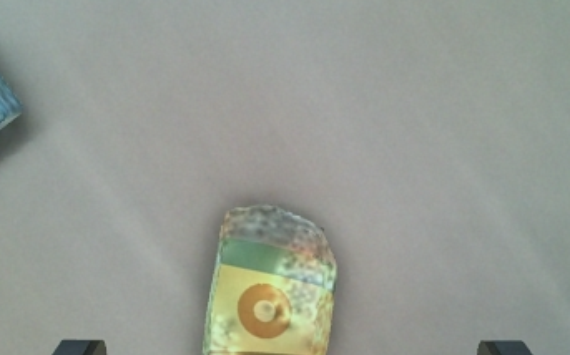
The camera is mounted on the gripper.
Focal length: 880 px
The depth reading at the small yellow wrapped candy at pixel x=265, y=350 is 25.6 centimetres.
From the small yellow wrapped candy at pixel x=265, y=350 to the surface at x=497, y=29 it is 11.4 centimetres.
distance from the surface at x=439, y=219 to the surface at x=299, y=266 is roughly 4.5 centimetres
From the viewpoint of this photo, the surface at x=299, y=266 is 25.2 centimetres away.
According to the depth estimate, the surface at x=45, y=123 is 25.6 centimetres from the camera.
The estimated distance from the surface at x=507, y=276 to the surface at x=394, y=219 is 3.8 centimetres.
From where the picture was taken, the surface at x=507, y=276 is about 26.5 centimetres away.
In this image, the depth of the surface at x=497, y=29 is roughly 25.1 centimetres.
